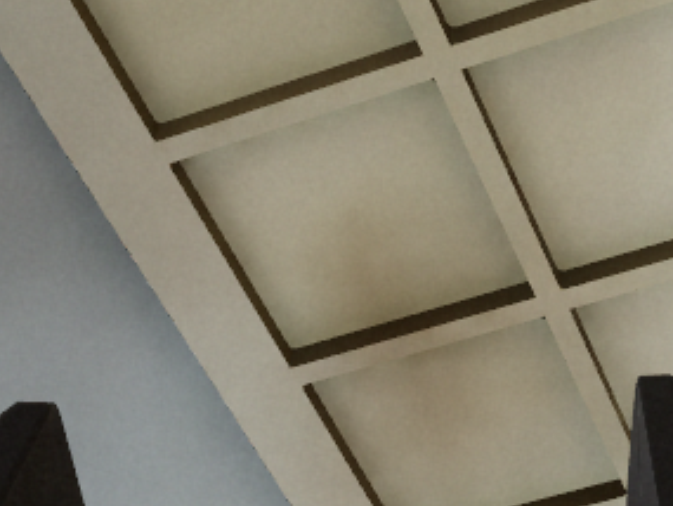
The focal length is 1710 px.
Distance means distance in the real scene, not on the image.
- straight-line distance pixel (272, 242) to pixel (258, 310): 0.8cm.
- straight-line distance pixel (409, 88) to pixel (237, 140): 1.7cm.
- straight-line distance pixel (648, 450) to pixel (416, 287): 6.9cm.
- pixel (582, 8) depth estimate: 14.8cm.
